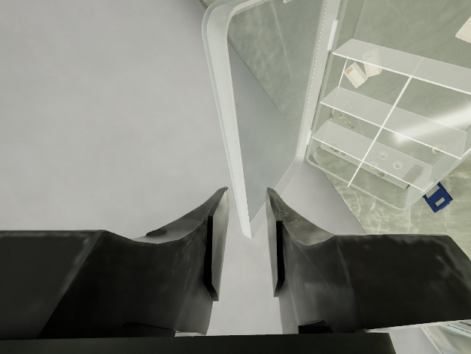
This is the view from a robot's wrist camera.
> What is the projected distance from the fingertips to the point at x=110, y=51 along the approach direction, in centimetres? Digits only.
18.2
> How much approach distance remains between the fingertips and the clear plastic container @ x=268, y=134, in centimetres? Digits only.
4.6
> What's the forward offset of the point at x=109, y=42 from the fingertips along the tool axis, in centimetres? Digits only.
19.1
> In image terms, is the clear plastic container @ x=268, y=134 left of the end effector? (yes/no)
no
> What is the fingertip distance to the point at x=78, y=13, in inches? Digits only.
11.2
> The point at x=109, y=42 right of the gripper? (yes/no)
no
